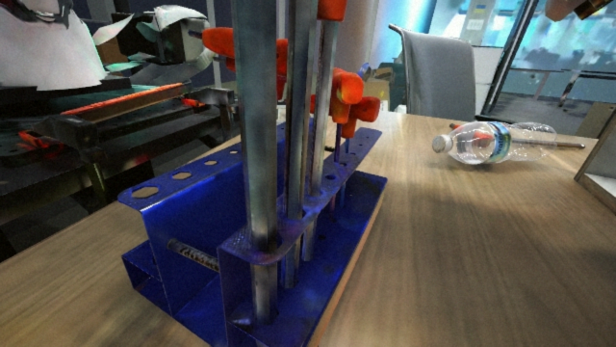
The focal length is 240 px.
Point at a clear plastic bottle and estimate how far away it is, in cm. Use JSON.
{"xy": [539, 136], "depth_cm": 37.1}
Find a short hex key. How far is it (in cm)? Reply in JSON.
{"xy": [346, 93], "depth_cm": 12.9}
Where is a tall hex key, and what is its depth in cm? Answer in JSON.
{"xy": [326, 13], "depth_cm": 8.8}
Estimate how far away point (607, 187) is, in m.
0.31
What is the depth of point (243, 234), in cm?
9.7
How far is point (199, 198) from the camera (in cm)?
13.7
